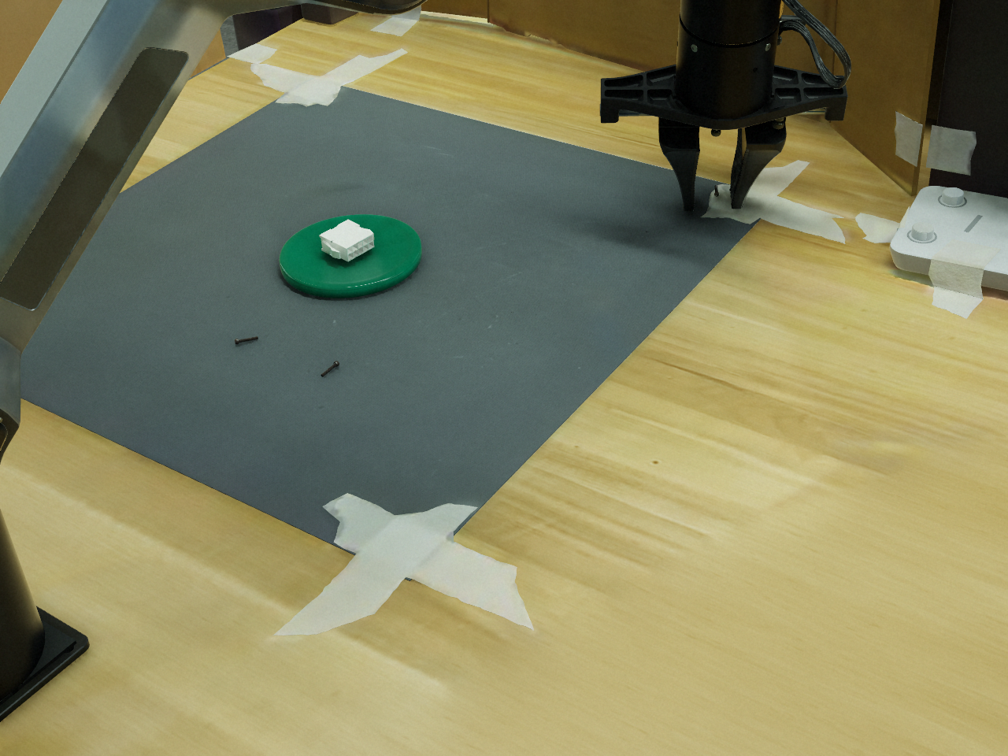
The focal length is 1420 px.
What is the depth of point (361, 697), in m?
0.603
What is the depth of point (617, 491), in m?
0.699
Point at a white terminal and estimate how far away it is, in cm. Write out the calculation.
Location: (353, 237)
Edge pixels: (325, 252), (368, 229)
Size in pixels = sqrt((368 - 325)^2 + (252 - 229)^2) = 49 px
True size: about 3.1 cm
Distance from the camera = focal length * true size / size in pixels = 1420 * 3.1 / 49 = 89.8 cm
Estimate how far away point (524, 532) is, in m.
0.679
